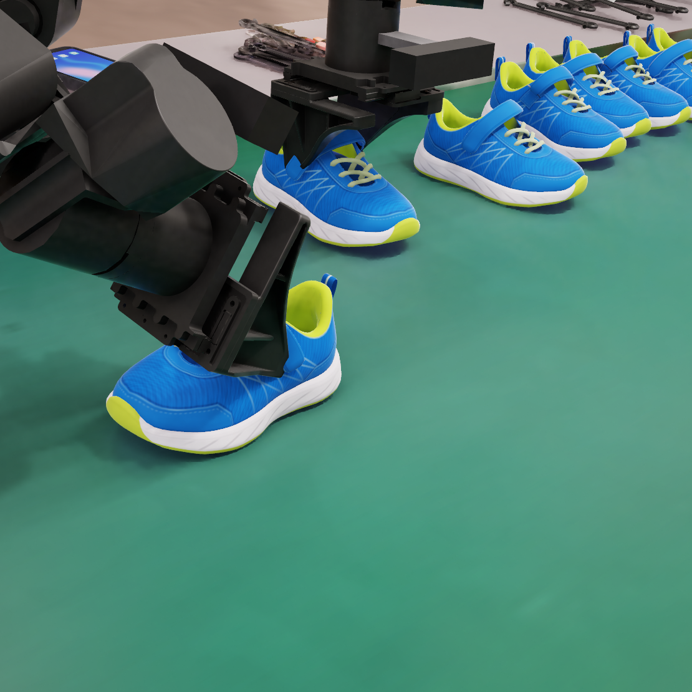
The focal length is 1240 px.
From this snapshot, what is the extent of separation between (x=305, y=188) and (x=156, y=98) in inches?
18.44

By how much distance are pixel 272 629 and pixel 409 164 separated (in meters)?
0.674

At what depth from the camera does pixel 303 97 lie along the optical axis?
96.9 centimetres

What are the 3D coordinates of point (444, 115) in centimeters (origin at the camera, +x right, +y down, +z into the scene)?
(9.5, -22.0, 118.2)

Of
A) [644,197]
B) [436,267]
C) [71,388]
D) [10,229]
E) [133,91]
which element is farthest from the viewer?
[644,197]

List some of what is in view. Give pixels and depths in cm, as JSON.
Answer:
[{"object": "blue sneaker", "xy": [496, 143], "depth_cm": 113.6}]

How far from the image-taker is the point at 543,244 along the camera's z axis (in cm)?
107.1

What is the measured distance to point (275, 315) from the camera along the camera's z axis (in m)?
0.725

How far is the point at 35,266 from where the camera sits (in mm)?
927

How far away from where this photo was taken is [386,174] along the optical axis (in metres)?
1.173

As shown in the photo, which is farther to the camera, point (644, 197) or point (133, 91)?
point (644, 197)

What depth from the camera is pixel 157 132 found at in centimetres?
56.1

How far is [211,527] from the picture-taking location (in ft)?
2.236

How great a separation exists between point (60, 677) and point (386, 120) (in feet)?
1.924

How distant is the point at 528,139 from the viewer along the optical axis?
1.138m

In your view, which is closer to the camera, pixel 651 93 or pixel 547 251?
pixel 547 251

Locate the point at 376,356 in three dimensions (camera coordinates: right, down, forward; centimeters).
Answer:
(2.1, 0.7, 86.8)

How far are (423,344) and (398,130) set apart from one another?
0.455 meters
